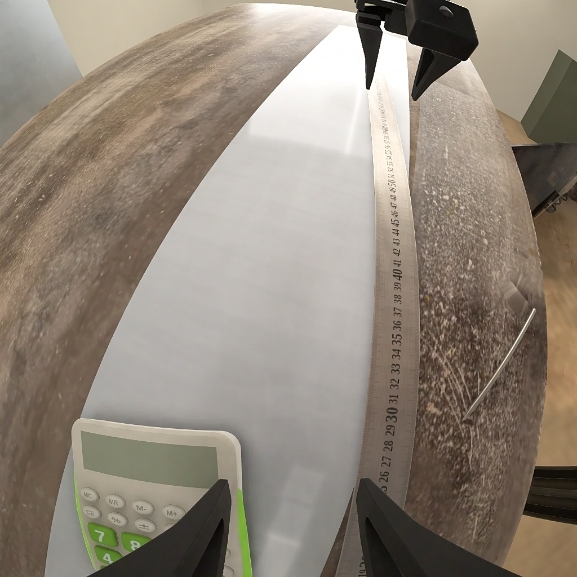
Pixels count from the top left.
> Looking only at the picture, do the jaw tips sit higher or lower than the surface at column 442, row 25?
Lower
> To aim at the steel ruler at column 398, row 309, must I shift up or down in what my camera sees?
Up
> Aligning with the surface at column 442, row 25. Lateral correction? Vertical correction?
8.6 cm right / 21.9 cm up
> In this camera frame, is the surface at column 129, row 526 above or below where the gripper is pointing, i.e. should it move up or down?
Down
